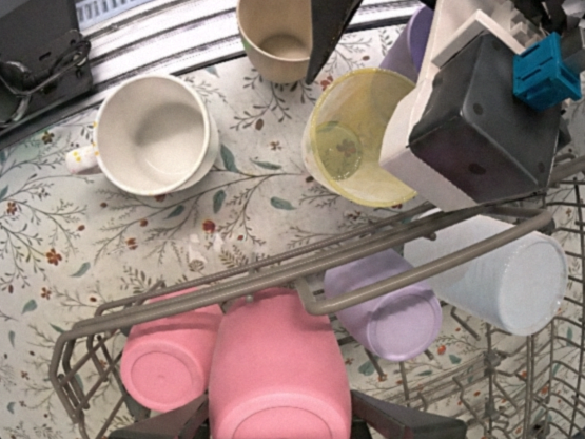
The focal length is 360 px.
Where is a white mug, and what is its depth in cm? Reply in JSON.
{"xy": [139, 127], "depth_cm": 32.0}
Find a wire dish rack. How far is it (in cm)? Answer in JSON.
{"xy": [160, 310], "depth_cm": 19.2}
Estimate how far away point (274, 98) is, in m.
0.333
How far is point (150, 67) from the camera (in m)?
0.336
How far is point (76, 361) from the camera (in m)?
0.364
